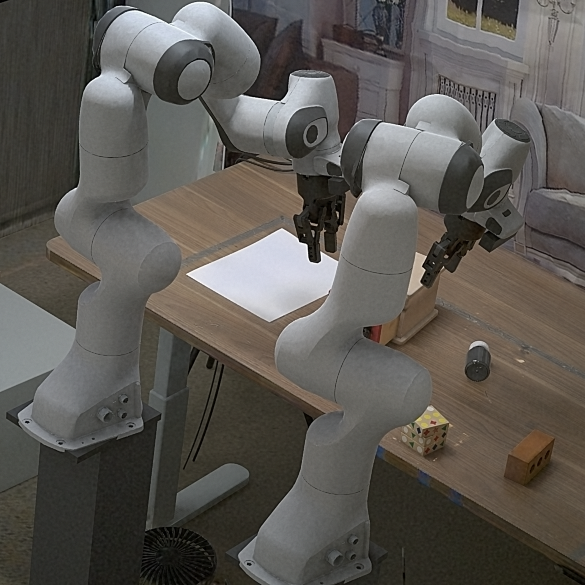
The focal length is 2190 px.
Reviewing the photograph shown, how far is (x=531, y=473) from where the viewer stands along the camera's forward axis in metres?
3.727

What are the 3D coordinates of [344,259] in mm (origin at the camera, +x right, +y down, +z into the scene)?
(76, -48, 3225)

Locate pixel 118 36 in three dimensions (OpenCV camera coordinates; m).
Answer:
(-0.272, -0.401, 3.420)

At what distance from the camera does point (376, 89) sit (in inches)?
177.52

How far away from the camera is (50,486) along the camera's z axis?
380.8 cm

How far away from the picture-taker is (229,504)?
5.026m

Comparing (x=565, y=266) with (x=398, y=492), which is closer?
(x=565, y=266)

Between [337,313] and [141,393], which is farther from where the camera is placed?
[141,393]

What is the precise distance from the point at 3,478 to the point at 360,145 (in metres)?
1.966

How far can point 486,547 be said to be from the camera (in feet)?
16.436

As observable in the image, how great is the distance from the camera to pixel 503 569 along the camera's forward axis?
4.947m

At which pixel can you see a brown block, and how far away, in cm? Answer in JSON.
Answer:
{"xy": [516, 465], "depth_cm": 371.0}

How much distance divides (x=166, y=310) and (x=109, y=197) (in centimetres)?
61.8

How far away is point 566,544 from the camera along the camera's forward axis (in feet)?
11.786

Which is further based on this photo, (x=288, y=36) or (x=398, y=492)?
(x=398, y=492)

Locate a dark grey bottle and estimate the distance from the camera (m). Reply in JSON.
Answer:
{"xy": [482, 365], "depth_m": 3.959}

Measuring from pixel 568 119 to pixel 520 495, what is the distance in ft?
2.820

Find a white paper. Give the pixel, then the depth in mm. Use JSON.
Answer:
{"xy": [277, 283], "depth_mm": 4194}

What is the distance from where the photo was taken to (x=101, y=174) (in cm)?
345.0

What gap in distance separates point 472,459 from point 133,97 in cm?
89.2
